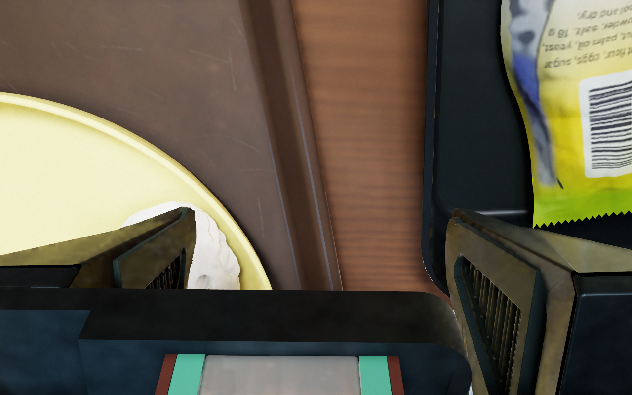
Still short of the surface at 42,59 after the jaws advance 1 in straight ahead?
yes
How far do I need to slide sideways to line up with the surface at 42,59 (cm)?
8.4 cm left
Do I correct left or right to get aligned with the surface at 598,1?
right
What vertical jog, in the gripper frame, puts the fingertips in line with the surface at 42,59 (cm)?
2.6 cm up
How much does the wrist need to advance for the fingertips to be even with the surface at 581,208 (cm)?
about 4.7 cm
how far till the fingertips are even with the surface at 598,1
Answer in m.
about 0.038 m
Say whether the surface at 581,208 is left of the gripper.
no
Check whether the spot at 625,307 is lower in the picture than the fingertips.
yes
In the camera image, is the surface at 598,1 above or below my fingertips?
above
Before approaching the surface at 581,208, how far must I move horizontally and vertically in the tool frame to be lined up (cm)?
8.5 cm right / 1.8 cm down
